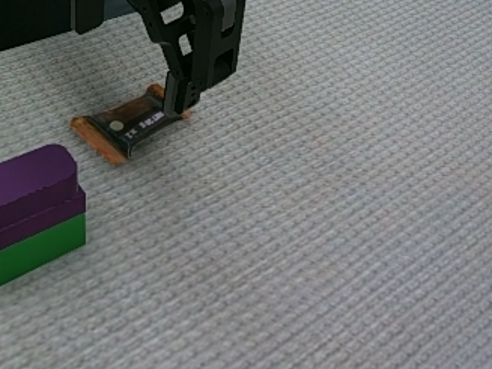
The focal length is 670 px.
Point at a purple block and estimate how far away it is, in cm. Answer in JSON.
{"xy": [39, 195], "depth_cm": 37.6}
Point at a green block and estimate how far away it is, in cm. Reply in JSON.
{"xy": [9, 270], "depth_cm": 40.6}
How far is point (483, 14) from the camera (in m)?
0.724
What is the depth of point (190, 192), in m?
0.488
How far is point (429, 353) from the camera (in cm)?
43.8
